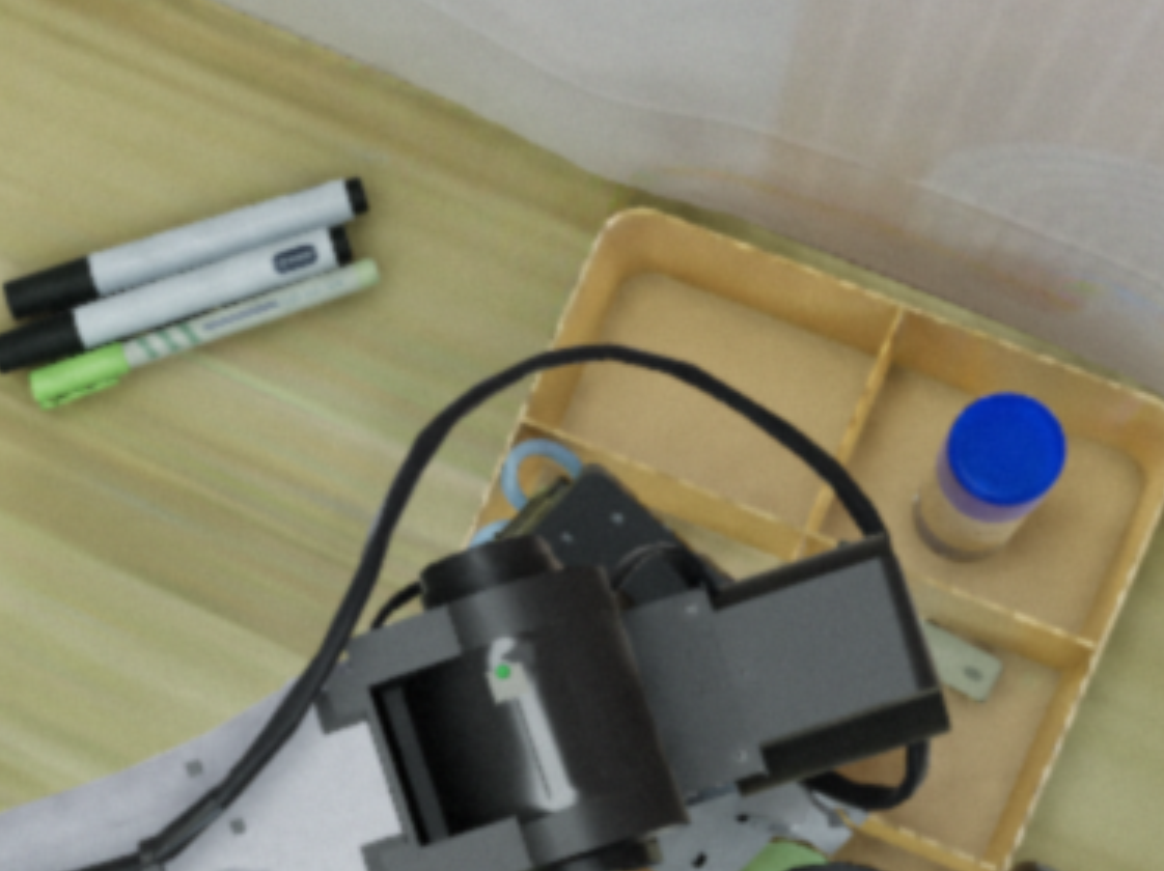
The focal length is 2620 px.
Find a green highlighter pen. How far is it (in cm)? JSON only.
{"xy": [228, 321], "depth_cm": 101.4}
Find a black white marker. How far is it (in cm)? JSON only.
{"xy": [228, 231], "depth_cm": 101.1}
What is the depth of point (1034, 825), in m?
0.956
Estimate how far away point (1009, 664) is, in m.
0.960
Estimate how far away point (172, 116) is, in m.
1.037
